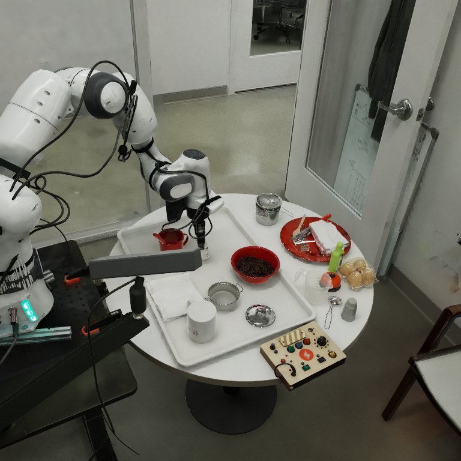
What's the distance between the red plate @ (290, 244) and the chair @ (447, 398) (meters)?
0.75
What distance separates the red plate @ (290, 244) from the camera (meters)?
1.75
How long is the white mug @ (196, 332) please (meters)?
0.12
